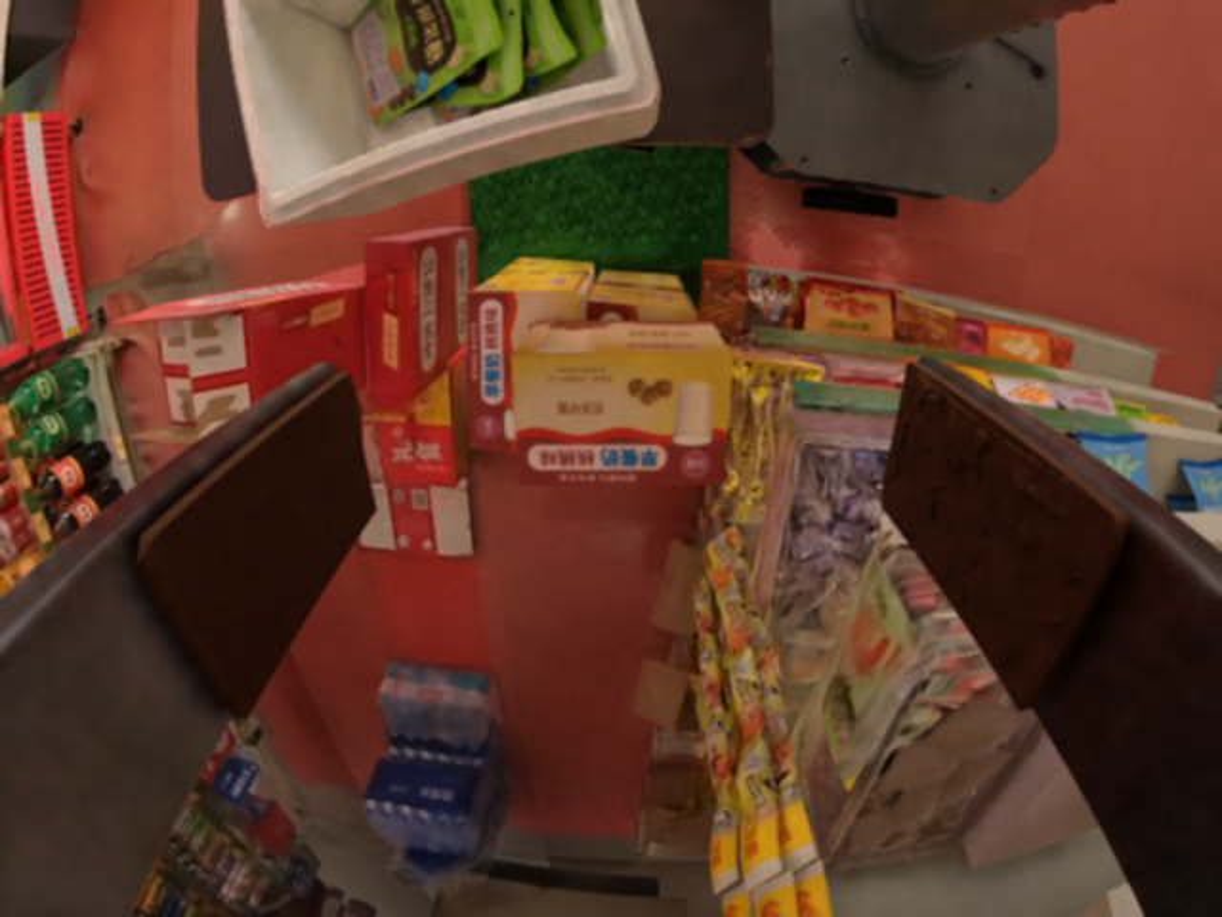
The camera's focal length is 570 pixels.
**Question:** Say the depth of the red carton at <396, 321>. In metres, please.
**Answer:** roughly 0.854 m

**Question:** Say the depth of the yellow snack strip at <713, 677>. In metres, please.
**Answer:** roughly 0.671 m

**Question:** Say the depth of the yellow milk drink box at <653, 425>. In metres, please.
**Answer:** roughly 0.710 m

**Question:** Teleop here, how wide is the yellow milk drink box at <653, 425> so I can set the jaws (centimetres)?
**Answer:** roughly 26.6 cm

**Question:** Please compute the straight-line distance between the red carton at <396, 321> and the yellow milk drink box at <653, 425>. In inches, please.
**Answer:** roughly 18.0 in

